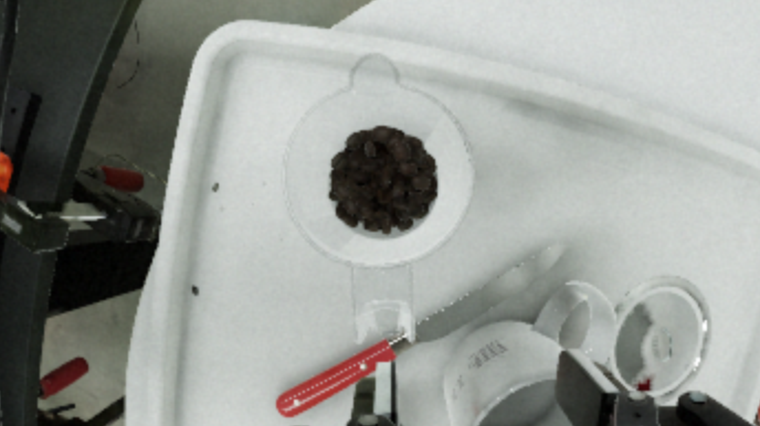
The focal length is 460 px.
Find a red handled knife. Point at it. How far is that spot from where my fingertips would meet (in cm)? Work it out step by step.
Where the fingertips would meet: at (476, 376), depth ≈ 16.4 cm
Red handled knife: at (434, 325), depth ≈ 27.9 cm
Forward = object depth − fingertip depth = 27.9 − 16.4 = 11.5 cm
Right of the fingertips ≈ -0.5 cm
Down from the fingertips ≈ -0.1 cm
Total distance = √(forward² + right² + down²) = √(11.5² + (-0.5)² + (-0.1)²) = 11.5 cm
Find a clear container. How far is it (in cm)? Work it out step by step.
Position in the image: (372, 301)
Opposite edges: (307, 240), (472, 154)
Size in pixels = √((472 − 307)² + (240 − 154)²) = 186 px
Real size ≈ 8.1 cm
Distance = focal length × real size / size in pixels = 460 × 8.1 / 186 = 20.0 cm
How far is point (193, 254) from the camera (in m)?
0.280
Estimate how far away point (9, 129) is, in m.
0.211
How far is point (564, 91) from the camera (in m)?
0.244
